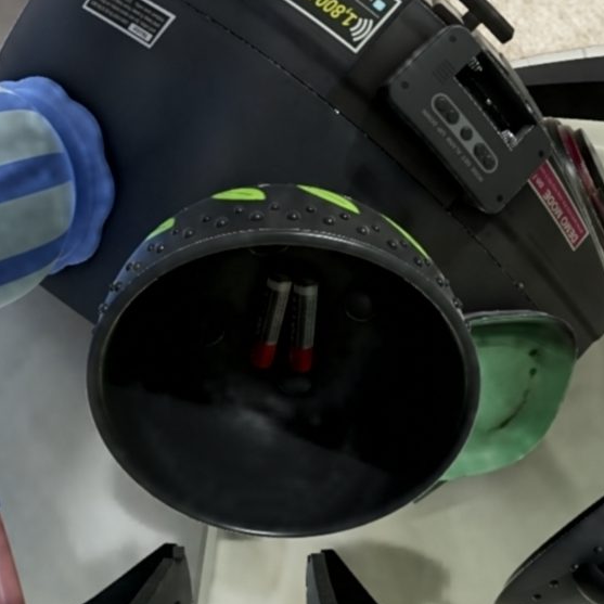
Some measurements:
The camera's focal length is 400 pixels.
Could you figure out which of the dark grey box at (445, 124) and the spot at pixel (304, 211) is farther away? the dark grey box at (445, 124)
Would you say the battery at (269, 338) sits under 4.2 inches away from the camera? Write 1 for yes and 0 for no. 0
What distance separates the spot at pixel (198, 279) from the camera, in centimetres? 17.0 centimetres
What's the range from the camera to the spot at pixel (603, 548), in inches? 3.5 inches
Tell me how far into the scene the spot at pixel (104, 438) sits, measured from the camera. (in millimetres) 110 millimetres
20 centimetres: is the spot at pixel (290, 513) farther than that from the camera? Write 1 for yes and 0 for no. 0
